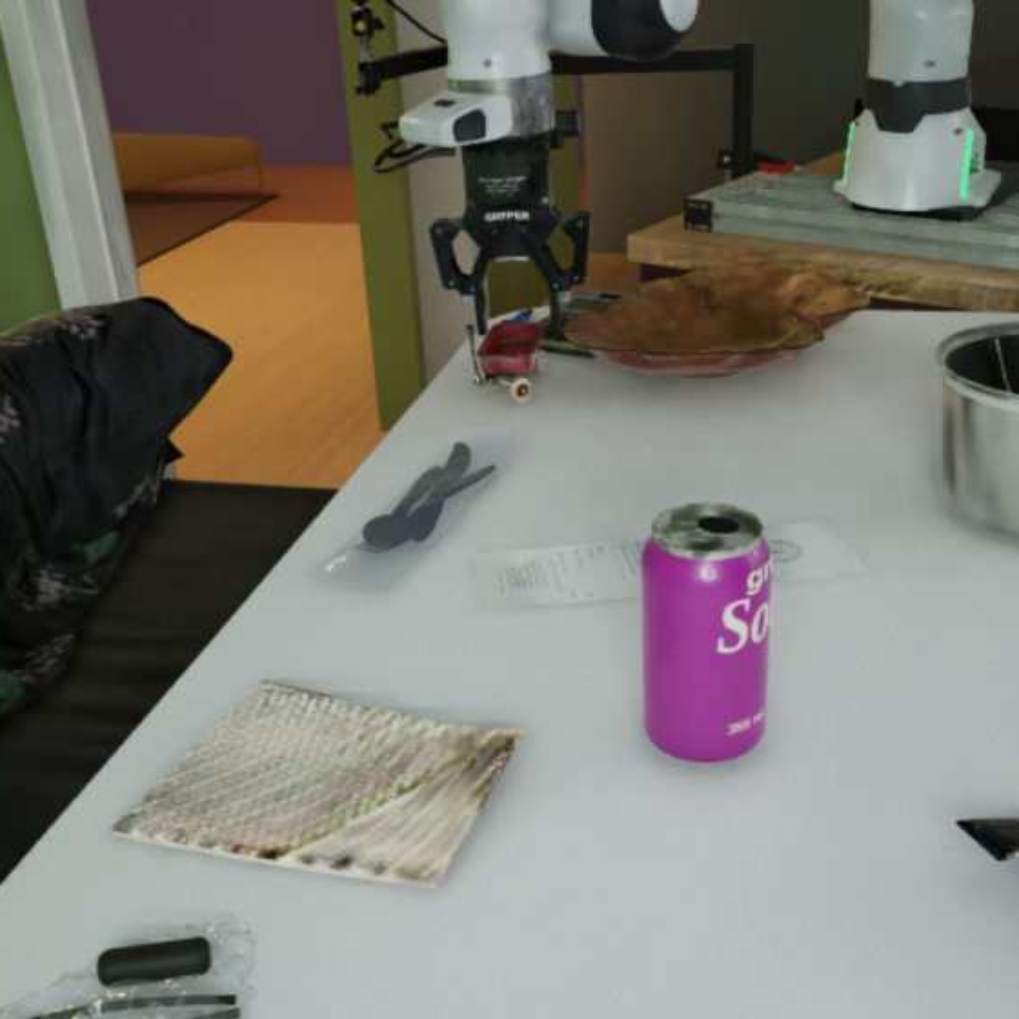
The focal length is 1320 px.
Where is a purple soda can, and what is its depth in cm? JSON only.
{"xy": [703, 696], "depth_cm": 65.1}
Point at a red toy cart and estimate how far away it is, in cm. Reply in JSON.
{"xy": [523, 348], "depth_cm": 123.3}
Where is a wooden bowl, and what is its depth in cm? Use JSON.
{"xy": [703, 315], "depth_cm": 131.4}
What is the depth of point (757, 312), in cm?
131.2
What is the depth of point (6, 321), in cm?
151.1
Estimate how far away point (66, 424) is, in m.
1.34
